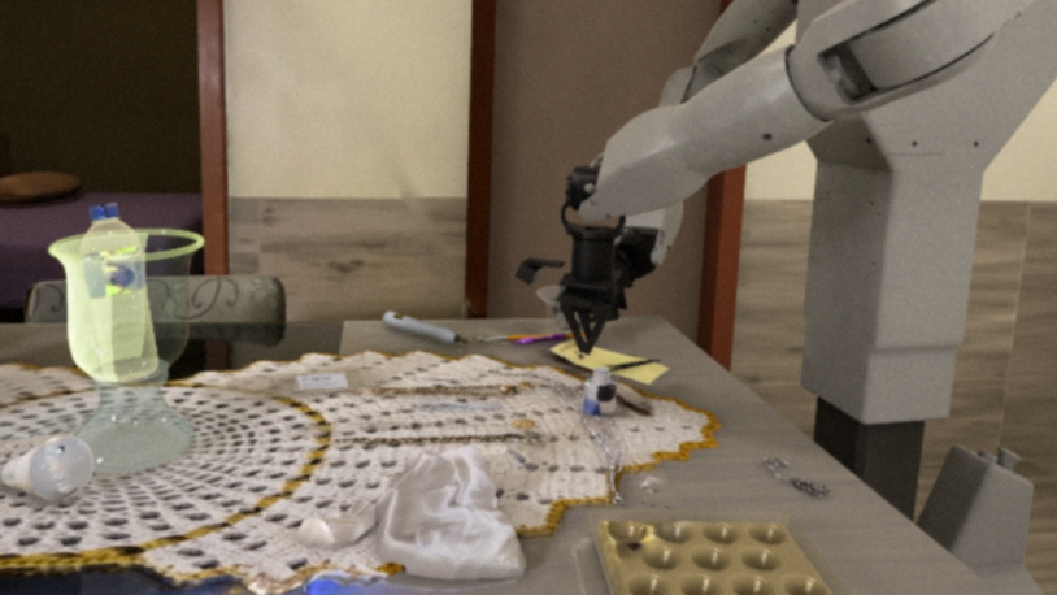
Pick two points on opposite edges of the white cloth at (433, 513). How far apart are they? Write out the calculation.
Actual size ~ 19.2 cm
Edges: (311, 519), (503, 510)
Size in pixels = sqrt((503 - 311)**2 + (519 - 510)**2) = 192 px
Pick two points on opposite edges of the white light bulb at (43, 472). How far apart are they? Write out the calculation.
Actual size ~ 5.8 cm
Edges: (33, 449), (55, 500)
Size in pixels = sqrt((55 - 33)**2 + (500 - 449)**2) = 56 px
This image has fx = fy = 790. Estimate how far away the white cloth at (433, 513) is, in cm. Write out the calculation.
Depth = focal length * actual size / size in pixels = 790 * 19.2 / 192 = 79.0 cm
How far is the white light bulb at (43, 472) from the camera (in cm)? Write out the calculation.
Depth = focal length * actual size / size in pixels = 790 * 5.8 / 56 = 81.8 cm
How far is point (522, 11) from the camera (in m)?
2.42
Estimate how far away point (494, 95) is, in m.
2.44
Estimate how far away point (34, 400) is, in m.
1.10
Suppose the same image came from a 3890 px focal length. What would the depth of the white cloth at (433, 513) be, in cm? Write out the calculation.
Depth = focal length * actual size / size in pixels = 3890 * 19.2 / 192 = 389.0 cm
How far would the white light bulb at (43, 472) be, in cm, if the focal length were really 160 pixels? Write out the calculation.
Depth = focal length * actual size / size in pixels = 160 * 5.8 / 56 = 16.6 cm
